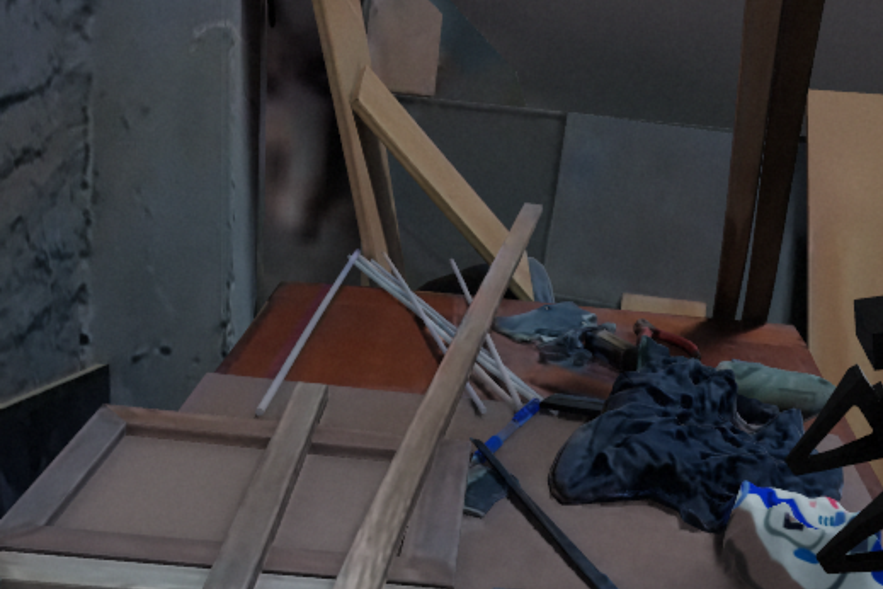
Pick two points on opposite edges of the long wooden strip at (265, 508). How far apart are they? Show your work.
True span ≈ 3.2 cm
Endpoints: (243, 498), (283, 516)
Apparent span = √((283 - 243)² + (516 - 498)²) = 44 px
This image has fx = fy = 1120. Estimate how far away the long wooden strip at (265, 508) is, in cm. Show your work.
Depth = focal length × true span / apparent span = 1120 × 3.2 / 44 = 81.5 cm
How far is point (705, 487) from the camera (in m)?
0.873
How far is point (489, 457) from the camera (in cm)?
91.0
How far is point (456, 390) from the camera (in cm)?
100.2
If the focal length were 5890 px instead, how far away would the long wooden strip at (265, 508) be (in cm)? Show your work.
Depth = focal length × true span / apparent span = 5890 × 3.2 / 44 = 428.4 cm
